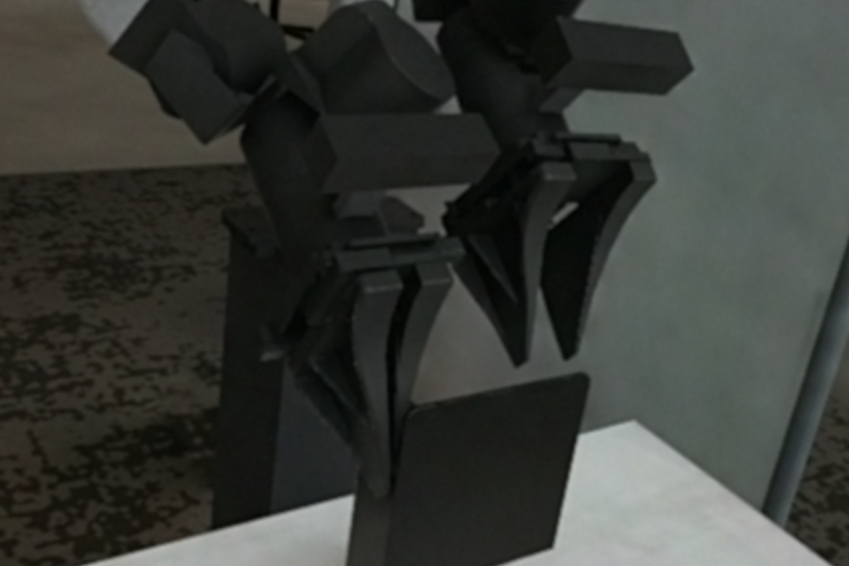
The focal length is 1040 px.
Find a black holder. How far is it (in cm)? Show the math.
Location: (469, 523)
Endpoints: (350, 521), (575, 447)
Size in the image = √((575 - 350)² + (521 - 447)²) = 237 px
Real size ≈ 13.4 cm
Distance = focal length · real size / size in the image = 1040 · 13.4 / 237 = 58.8 cm
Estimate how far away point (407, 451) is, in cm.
52.2
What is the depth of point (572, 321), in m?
0.615
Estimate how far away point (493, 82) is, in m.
0.598
